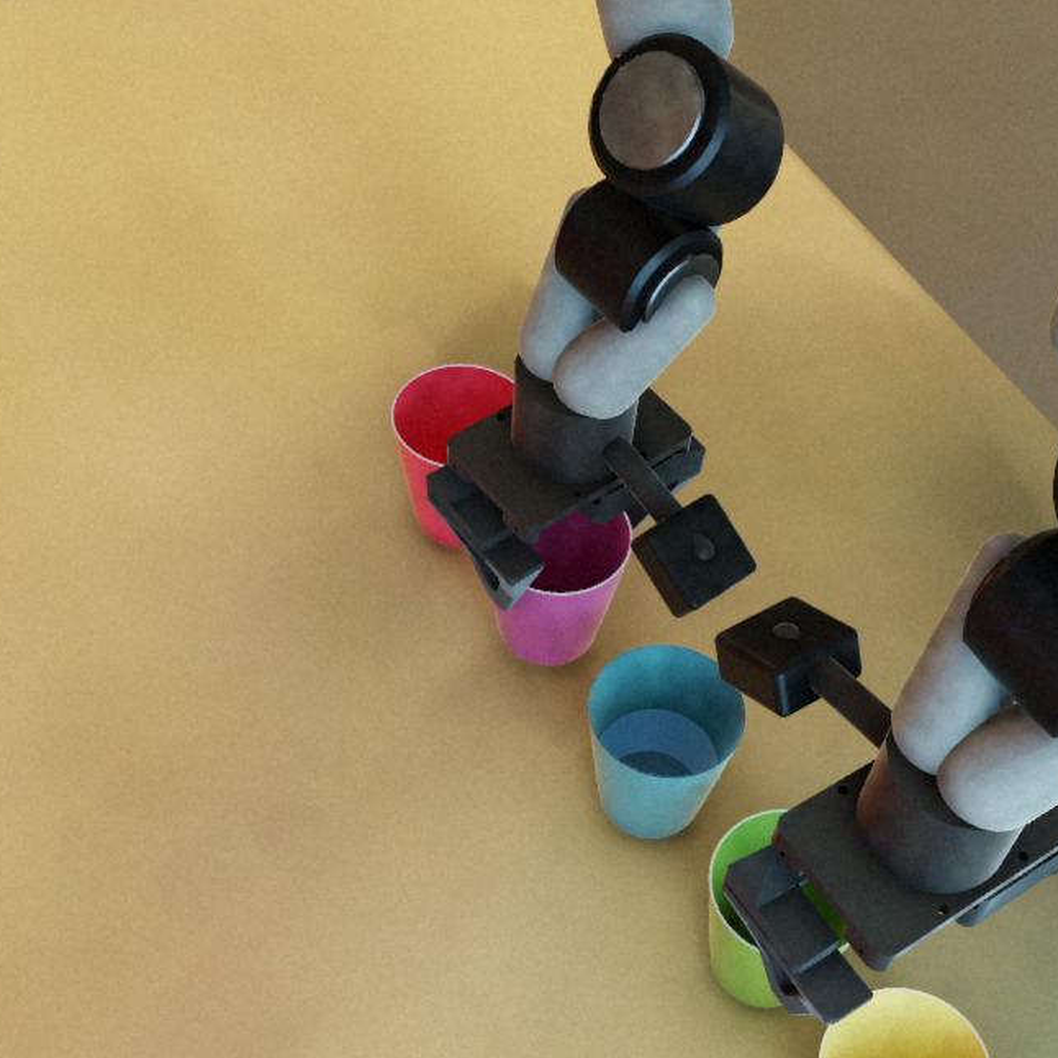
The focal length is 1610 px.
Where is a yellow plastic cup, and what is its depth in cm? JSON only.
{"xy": [885, 1055], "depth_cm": 76.6}
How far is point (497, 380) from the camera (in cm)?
90.8
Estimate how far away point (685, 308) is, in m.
0.672
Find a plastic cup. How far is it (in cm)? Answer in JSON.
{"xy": [636, 737], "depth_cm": 83.5}
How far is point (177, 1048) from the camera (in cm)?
74.5
